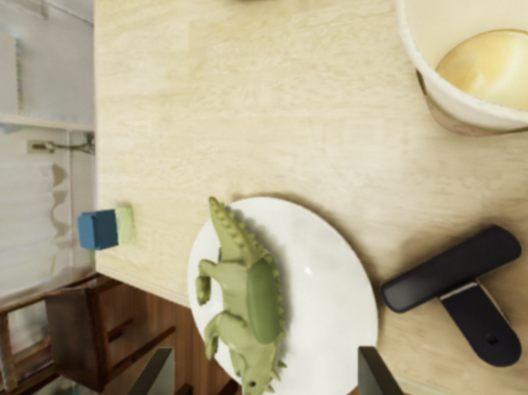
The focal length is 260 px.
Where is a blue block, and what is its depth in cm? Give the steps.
Position in the image: (113, 221)
Edges: (103, 209), (109, 247)
Size in pixels = √((109 - 103)² + (247 - 209)²) = 38 px
Real size ≈ 4.3 cm
Distance = focal length × real size / size in pixels = 260 × 4.3 / 38 = 29.4 cm
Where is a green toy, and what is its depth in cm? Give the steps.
Position in the image: (248, 275)
Edges: (198, 302), (280, 291)
Size in pixels = √((280 - 198)² + (302 - 291)²) = 83 px
Real size ≈ 6.5 cm
Distance = focal length × real size / size in pixels = 260 × 6.5 / 83 = 20.4 cm
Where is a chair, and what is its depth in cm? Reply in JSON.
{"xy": [80, 354], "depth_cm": 120.9}
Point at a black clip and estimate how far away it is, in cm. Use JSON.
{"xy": [457, 271], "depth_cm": 16.2}
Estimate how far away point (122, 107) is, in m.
0.31
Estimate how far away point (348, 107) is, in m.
0.20
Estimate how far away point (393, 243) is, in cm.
18.9
